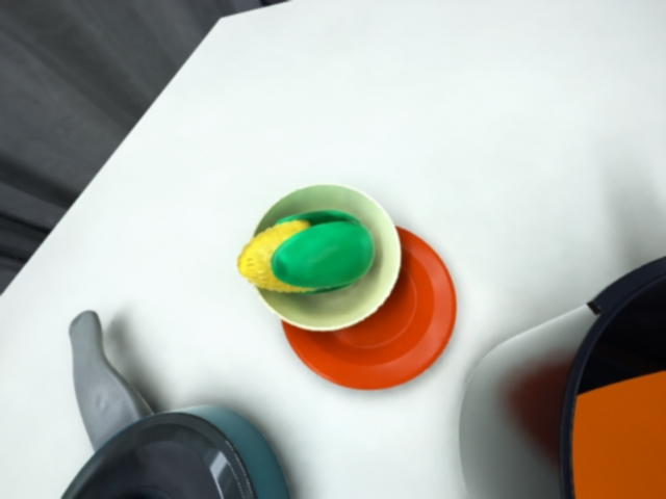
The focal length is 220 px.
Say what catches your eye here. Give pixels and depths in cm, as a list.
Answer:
- teal cookware (106, 394): 12.7 cm
- toy corn cob (292, 264): 9.7 cm

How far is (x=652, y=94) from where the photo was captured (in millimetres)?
158

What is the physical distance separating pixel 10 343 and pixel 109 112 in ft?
2.266

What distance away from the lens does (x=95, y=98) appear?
57.0cm

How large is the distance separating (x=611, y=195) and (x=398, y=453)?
0.191 m

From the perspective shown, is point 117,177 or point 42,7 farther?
point 42,7

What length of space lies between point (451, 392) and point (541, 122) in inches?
7.98

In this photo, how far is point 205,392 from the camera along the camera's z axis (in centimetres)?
13.7

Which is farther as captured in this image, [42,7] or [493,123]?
[42,7]

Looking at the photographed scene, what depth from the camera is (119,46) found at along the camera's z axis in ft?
2.028

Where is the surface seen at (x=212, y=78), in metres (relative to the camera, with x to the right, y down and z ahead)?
(-0.176, -0.250, 0.325)

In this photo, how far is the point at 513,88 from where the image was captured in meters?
0.189

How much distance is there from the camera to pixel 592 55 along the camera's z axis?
7.29 inches

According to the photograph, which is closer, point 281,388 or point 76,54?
point 281,388

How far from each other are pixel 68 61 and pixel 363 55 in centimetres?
80.9

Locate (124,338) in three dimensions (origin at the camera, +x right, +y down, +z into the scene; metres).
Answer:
(-0.156, 0.066, 0.166)

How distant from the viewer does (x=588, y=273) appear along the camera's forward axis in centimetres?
12.0

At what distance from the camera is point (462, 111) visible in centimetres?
19.0
